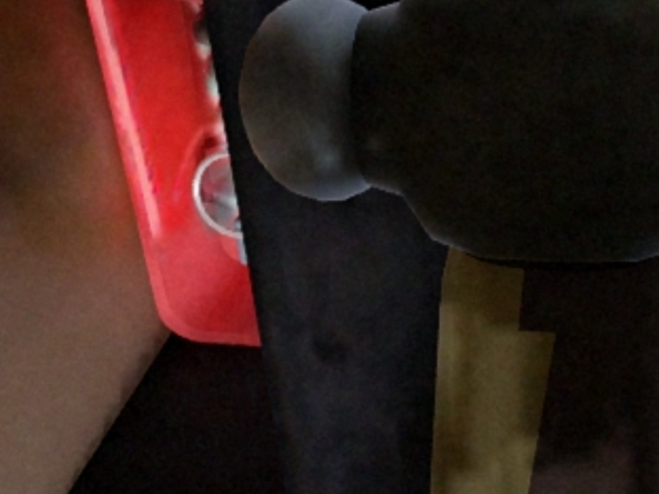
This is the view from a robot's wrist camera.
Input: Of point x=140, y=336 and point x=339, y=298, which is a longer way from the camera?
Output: point x=140, y=336
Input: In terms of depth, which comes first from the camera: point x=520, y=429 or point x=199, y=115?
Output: point x=520, y=429
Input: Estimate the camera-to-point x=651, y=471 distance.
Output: roughly 2.7 inches
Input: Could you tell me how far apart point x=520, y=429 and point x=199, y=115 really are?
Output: roughly 8.5 inches
